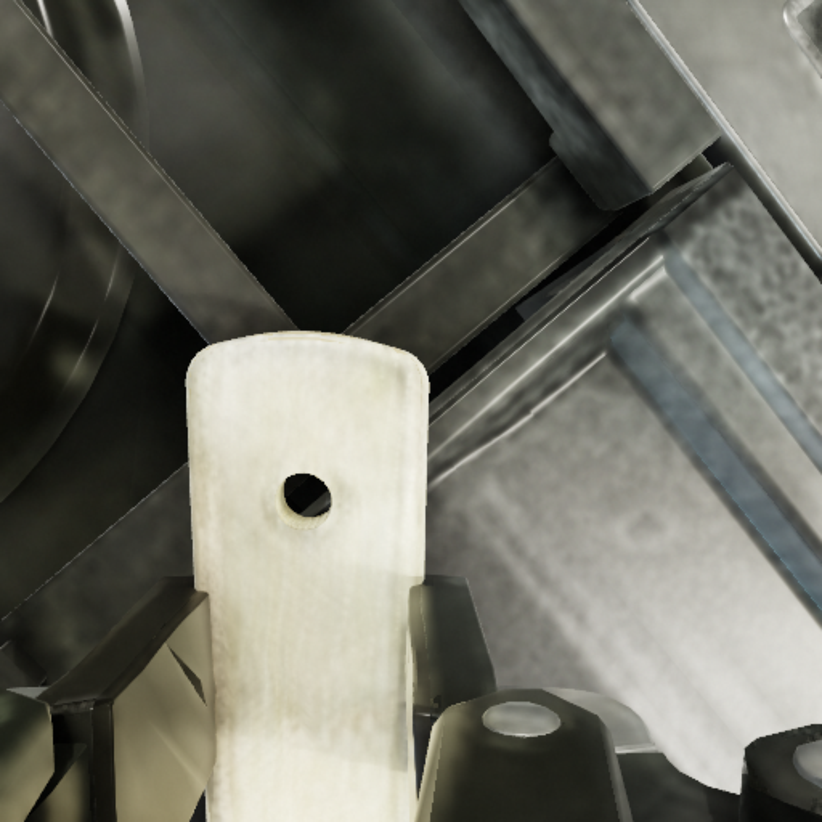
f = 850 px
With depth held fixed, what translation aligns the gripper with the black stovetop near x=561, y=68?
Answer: right: 0.03m / up: 0.07m
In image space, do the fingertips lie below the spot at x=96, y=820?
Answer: no
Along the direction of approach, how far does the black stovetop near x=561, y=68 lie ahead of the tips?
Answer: 0.02m
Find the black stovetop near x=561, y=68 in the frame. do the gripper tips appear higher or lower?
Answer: lower
